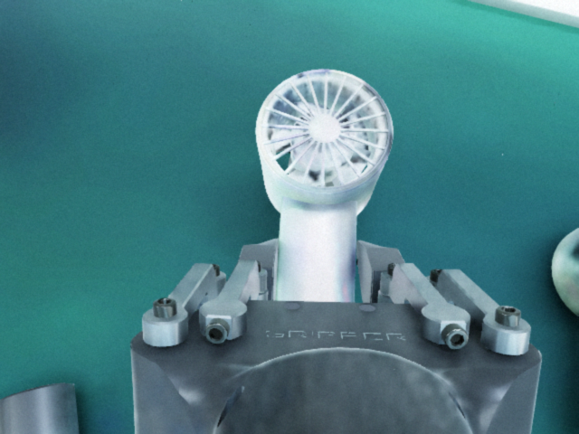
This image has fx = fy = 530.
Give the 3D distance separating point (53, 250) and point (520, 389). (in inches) Roughly 9.9 inches.
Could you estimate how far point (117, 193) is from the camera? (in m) Roughly 0.303 metres.
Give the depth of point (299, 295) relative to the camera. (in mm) Roughly 210 millimetres.
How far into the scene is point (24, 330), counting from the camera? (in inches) Roughly 10.6 inches.
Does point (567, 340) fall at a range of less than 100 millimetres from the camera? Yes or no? No.
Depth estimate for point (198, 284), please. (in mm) Roughly 138 millimetres.
